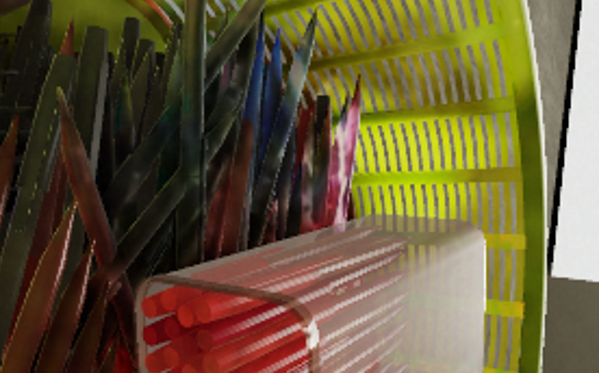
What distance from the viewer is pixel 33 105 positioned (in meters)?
0.23

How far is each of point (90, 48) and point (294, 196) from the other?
0.11 metres

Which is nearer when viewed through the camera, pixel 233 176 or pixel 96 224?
pixel 96 224

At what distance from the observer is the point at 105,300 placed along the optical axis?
0.20 m

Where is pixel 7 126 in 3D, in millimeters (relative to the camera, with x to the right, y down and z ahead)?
(-98, -20, 222)

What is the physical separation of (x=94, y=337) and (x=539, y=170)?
21.4 cm

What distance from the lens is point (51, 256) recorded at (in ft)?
0.61

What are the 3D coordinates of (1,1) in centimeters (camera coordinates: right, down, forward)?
(-9.4, -5.9, 21.0)

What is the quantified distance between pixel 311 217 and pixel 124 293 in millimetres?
100

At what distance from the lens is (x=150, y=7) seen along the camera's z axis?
300 mm

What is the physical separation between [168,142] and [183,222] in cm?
3.1

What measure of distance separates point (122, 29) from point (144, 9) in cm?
2.2

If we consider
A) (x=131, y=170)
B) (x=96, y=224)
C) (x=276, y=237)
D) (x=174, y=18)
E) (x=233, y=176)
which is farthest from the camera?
(x=174, y=18)

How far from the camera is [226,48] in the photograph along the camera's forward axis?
0.784ft

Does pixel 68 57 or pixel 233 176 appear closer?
pixel 68 57

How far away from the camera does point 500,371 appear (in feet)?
1.01

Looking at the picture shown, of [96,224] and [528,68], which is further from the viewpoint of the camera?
[528,68]

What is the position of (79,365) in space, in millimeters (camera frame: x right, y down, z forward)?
(-67, 56, 195)

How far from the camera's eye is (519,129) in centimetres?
28.3

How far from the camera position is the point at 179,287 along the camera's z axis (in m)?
0.20

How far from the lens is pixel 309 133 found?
286 millimetres

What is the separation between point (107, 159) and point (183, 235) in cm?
3.8

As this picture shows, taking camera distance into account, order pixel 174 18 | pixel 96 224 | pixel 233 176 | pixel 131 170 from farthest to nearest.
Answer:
pixel 174 18
pixel 233 176
pixel 131 170
pixel 96 224
